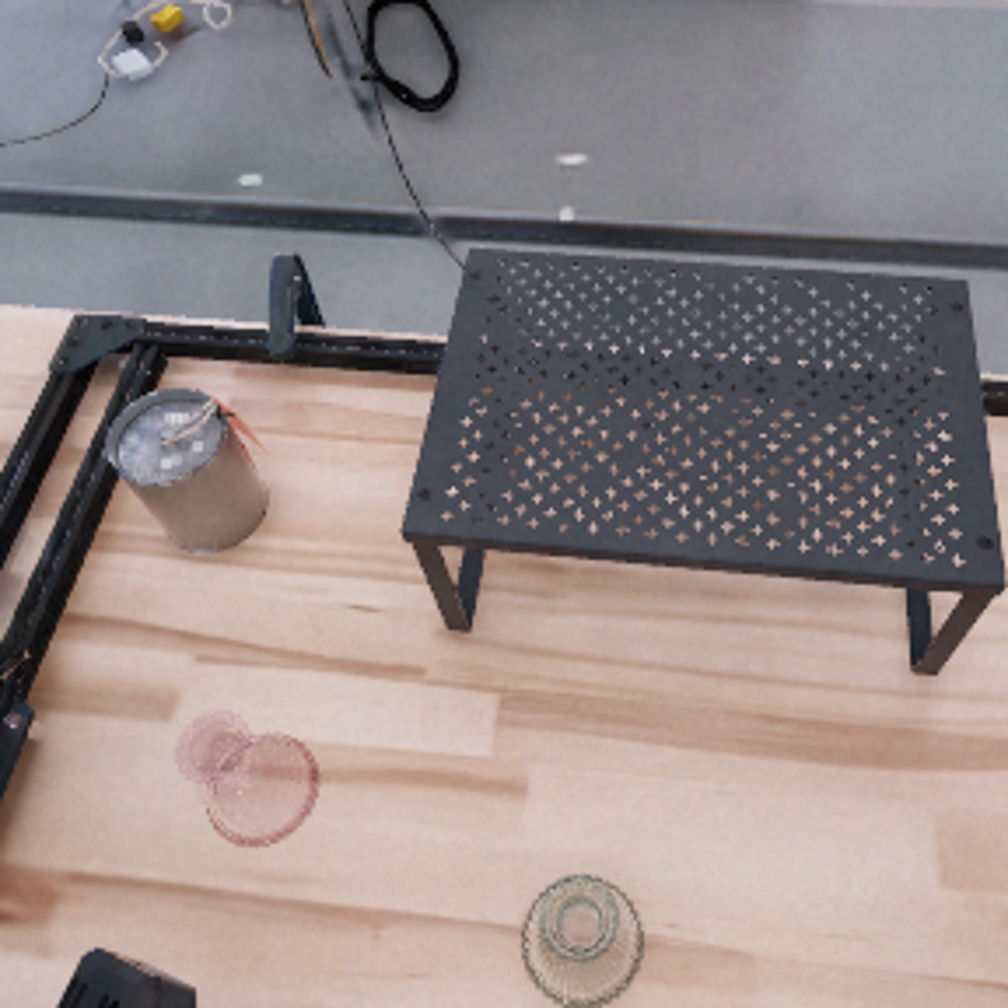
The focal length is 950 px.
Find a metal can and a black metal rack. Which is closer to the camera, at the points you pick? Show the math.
Metal can: pixel (211, 526), depth ≈ 64.4 cm
Black metal rack: pixel (960, 376), depth ≈ 56.1 cm
Depths: 56.1 < 64.4
Closer to the camera: black metal rack
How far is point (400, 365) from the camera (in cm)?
74.7
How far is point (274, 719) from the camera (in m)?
0.605
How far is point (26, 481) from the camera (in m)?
0.685
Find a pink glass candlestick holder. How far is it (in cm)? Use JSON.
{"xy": [271, 806], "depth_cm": 54.5}
